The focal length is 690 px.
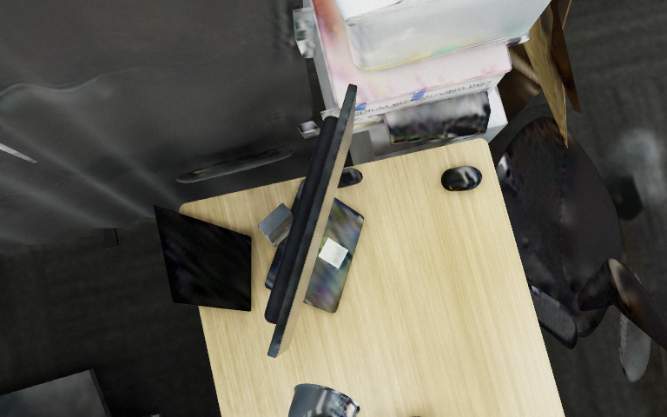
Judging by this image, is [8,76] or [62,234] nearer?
[8,76]

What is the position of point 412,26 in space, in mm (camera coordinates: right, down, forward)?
(145, -336, 1277)

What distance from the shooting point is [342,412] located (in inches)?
43.24

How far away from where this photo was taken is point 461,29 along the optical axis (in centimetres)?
135.2

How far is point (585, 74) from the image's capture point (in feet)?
8.131

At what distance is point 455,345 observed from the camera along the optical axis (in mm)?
1596

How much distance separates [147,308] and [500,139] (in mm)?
1350

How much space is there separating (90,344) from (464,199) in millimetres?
1379

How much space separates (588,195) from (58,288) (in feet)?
5.609

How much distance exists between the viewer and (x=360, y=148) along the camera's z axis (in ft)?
6.782

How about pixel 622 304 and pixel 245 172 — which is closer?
pixel 622 304

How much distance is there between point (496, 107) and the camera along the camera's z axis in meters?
1.798

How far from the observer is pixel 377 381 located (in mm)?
1580

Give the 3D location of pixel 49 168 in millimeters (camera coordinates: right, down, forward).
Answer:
(-627, -89, 1524)

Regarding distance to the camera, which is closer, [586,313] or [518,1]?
[518,1]

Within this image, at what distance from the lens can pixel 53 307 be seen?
231.4 cm

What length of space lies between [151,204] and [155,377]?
0.600m

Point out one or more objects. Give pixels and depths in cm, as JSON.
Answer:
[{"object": "dark glossy rectangular panel", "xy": [334, 234], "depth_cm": 161.9}, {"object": "black flat panel", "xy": [197, 247], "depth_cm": 159.2}, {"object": "black computer mouse", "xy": [458, 182], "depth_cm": 162.1}]
